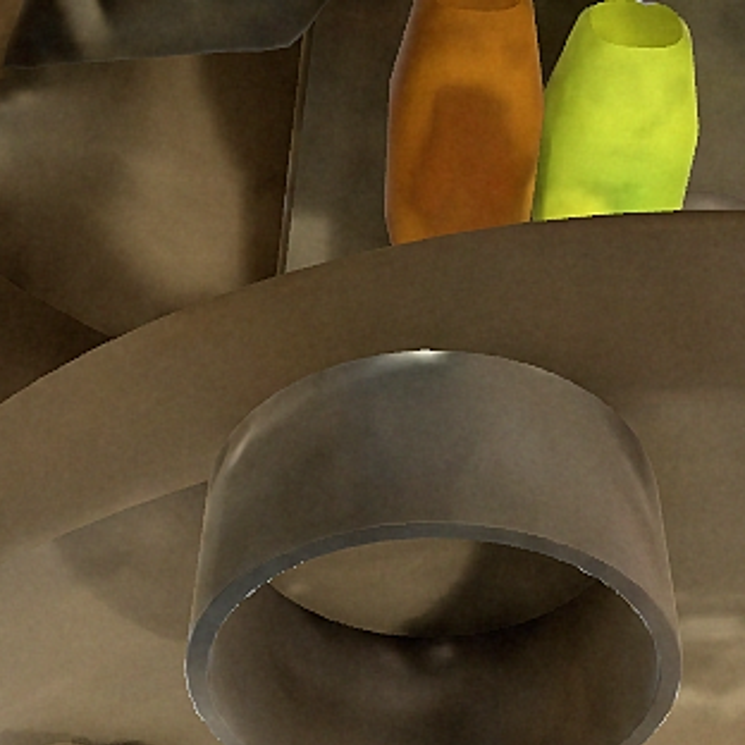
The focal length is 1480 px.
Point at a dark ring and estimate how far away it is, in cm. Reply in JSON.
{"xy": [411, 447], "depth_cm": 16.8}
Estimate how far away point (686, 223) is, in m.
0.209
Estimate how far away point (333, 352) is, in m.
0.204
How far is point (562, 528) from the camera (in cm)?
16.4
